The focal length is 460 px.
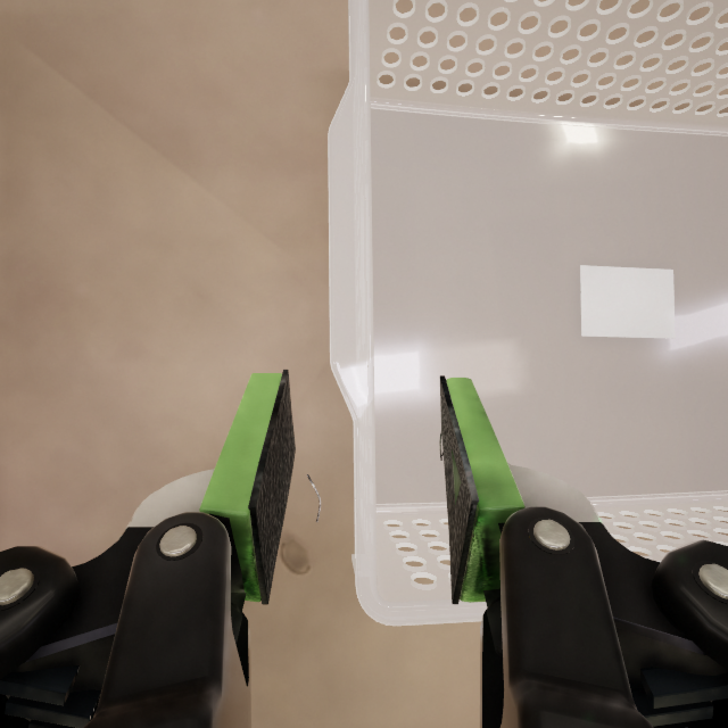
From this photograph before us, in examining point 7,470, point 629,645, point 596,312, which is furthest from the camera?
point 596,312

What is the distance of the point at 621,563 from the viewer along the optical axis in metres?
0.063

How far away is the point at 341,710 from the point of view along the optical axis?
0.201 m

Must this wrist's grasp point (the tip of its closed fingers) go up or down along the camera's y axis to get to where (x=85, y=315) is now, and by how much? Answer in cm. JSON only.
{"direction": "up", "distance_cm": 3.1}

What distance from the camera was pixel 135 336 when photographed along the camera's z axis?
7.79 inches

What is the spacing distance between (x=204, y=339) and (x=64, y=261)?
66 mm

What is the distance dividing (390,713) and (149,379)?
0.180 meters

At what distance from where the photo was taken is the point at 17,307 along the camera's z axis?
0.631ft

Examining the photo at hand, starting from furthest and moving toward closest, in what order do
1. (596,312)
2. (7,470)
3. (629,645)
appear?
1. (596,312)
2. (7,470)
3. (629,645)

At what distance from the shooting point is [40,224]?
0.195 m

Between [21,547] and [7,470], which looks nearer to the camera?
[21,547]

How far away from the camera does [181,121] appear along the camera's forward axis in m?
0.205

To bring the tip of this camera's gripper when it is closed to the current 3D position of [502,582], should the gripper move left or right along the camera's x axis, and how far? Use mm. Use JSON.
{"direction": "right", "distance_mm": 17}

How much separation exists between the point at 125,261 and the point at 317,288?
8.3cm

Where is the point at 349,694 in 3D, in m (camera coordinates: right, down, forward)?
(-0.006, 0.144, 0.202)

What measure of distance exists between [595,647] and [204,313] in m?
0.187

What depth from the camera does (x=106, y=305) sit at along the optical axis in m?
0.197

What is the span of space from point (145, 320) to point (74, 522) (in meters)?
0.088

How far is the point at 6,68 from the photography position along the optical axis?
0.196m

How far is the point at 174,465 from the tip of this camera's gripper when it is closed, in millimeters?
126

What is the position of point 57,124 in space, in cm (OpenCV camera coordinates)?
(-13.1, -10.2, 19.8)

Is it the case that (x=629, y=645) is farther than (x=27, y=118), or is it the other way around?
(x=27, y=118)

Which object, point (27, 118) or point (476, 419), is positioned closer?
point (476, 419)

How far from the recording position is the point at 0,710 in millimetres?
64

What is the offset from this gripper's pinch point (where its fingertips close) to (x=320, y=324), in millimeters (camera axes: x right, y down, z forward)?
(-20, -28, 103)

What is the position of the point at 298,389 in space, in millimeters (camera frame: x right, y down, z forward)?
(-29, 11, 206)

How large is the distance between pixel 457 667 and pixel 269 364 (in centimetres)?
16.0
